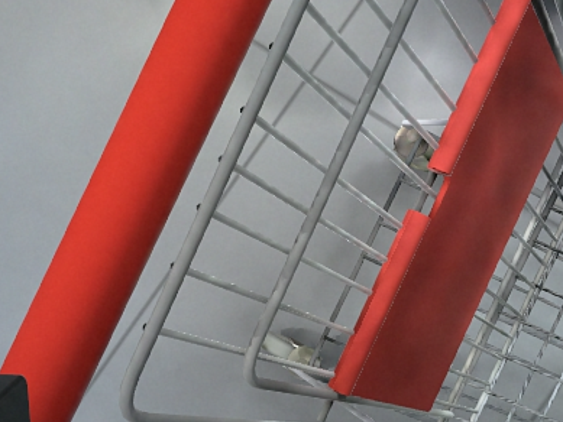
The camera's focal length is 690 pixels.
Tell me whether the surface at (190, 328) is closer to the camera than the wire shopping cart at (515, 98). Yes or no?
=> no
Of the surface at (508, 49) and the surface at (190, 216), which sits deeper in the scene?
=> the surface at (190, 216)
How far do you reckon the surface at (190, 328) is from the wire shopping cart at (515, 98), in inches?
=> Approximately 31.6 inches.
